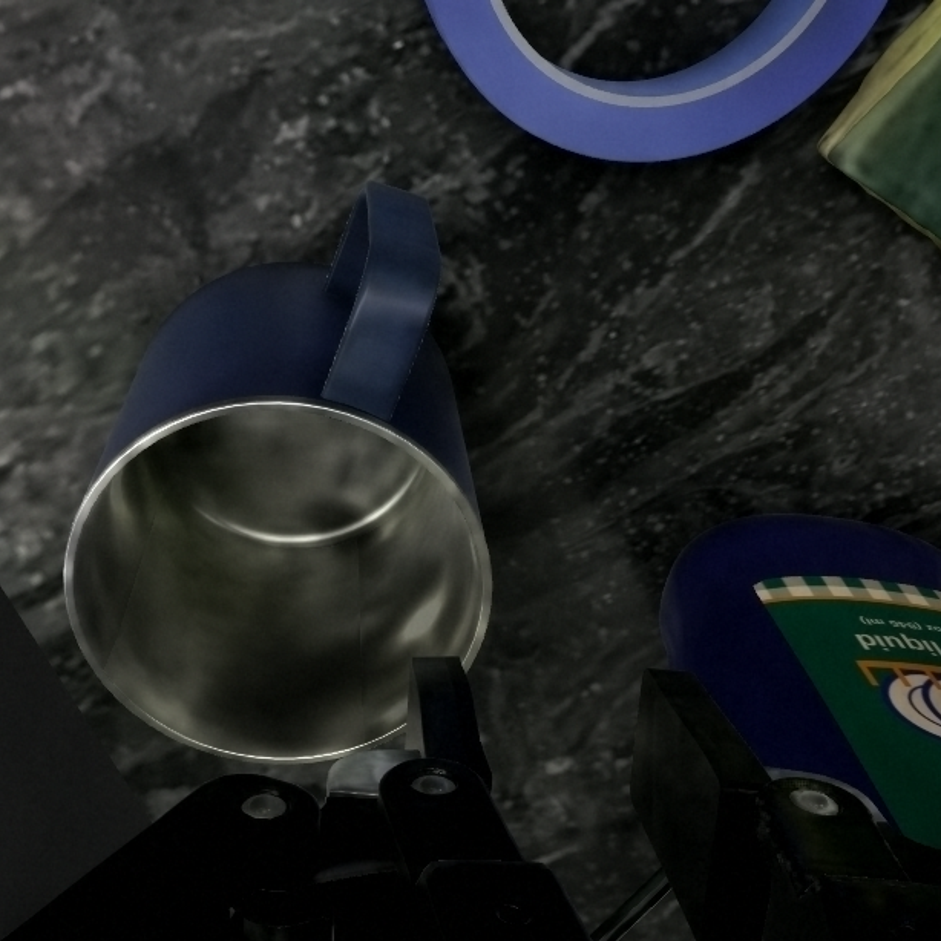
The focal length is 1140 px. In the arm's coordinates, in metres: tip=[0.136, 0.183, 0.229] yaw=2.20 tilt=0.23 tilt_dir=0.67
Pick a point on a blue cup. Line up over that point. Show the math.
Blue cup: pixel (314, 506)
Spot straight below the gripper: (452, 352)
Offset right in the image ~ -0.037 m
Offset up in the image ~ -0.045 m
Image right, in the arm's axes = (cos(yaw), sin(yaw)) = (cos(2.20), sin(2.20)) = (-0.589, 0.808)
Image up, in the arm's axes = (-sin(yaw), cos(yaw)) = (-0.808, -0.589)
Move = offset right * image right + offset up * image up = -0.037 * (-0.589, 0.808) + (-0.045) * (-0.808, -0.589) = (0.058, -0.003) m
New position = tip + move = (0.136, 0.183) + (0.058, -0.003) = (0.194, 0.180) m
Distance to move = sqrt(0.058**2 + (-0.003)**2) = 0.058 m
Lined up before the move (within 0.02 m)? 0.058 >= 0.02, so no
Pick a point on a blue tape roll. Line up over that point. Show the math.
Blue tape roll: pixel (566, 100)
Spot straight below the gripper: (452, 352)
Offset right in the image ~ 0.017 m
Offset up in the image ~ 0.069 m
Image right, in the arm's axes = (cos(yaw), sin(yaw)) = (cos(2.20), sin(2.20)) = (-0.589, 0.808)
Image up, in the arm's axes = (-sin(yaw), cos(yaw)) = (-0.808, -0.589)
Move = offset right * image right + offset up * image up = 0.017 * (-0.589, 0.808) + 0.069 * (-0.808, -0.589) = (-0.066, -0.027) m
New position = tip + move = (0.136, 0.183) + (-0.066, -0.027) = (0.070, 0.156) m
Distance to move = sqrt((-0.066)**2 + (-0.027)**2) = 0.071 m
Lined up before the move (within 0.02 m)? 0.071 >= 0.02, so no
